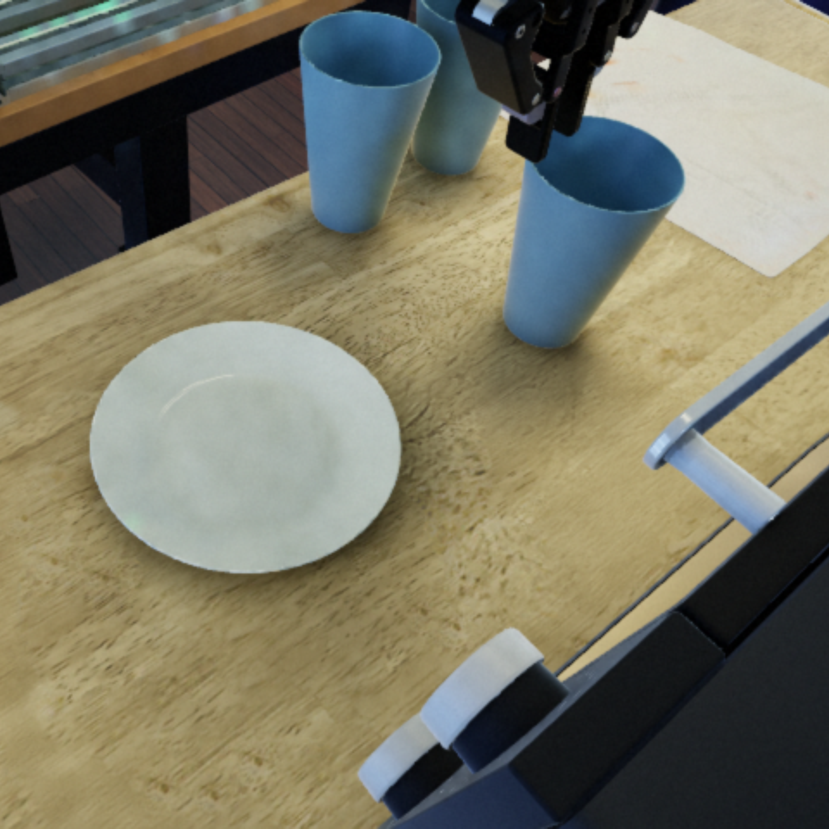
The real width of the white plate is roughly 171 mm.
